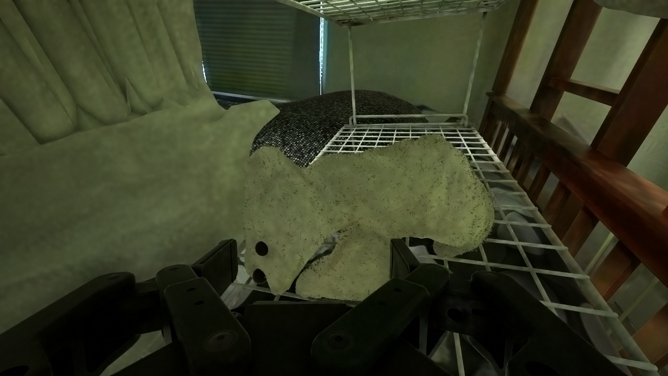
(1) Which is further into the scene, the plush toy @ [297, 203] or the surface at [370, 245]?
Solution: surface at [370, 245]
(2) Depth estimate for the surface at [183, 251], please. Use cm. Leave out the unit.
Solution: 14.3
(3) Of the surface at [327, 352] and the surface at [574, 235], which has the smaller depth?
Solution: surface at [327, 352]
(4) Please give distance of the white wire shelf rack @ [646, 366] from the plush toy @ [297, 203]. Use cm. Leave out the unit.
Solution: 18.0
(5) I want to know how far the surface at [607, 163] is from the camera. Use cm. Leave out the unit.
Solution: 43.5
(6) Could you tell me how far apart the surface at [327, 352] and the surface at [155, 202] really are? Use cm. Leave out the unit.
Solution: 11.4
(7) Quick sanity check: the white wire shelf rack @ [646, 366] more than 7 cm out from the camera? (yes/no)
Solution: Yes.
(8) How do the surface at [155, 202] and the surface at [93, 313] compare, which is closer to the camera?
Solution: surface at [93, 313]
